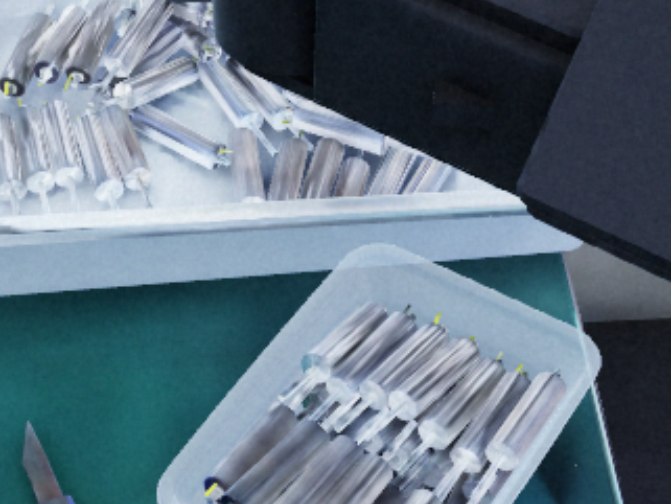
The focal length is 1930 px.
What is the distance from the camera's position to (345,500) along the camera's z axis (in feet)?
2.48

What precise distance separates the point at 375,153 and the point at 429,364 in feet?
0.65

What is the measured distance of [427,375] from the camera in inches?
32.10

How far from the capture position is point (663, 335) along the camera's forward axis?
1.59 m

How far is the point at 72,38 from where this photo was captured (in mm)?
1016

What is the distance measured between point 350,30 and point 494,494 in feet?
0.75

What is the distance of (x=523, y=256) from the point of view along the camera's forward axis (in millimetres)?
954

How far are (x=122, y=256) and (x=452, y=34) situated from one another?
31.5cm

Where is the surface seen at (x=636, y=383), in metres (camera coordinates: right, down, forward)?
(0.243, 0.106, 1.553)

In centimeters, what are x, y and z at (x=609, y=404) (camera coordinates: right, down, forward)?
(21.8, 12.2, 153.7)

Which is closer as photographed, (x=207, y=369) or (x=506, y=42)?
(x=506, y=42)

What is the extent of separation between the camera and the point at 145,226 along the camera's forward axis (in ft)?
2.86

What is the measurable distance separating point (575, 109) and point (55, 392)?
371 mm

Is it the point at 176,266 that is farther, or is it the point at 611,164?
the point at 176,266

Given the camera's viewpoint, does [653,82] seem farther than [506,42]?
No

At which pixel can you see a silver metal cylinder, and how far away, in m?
(287, 189), 0.951 m

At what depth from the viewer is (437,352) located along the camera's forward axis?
0.84 metres

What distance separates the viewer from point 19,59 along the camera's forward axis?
100.3 cm
